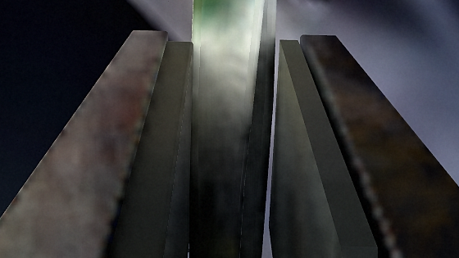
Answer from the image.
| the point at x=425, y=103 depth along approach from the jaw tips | 3.5 inches |
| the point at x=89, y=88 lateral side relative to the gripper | Left |
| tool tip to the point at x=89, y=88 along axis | 3.5 inches |
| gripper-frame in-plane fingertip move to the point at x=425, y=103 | Right by 2.1 inches, down by 1.3 inches |
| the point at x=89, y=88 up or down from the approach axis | Down |
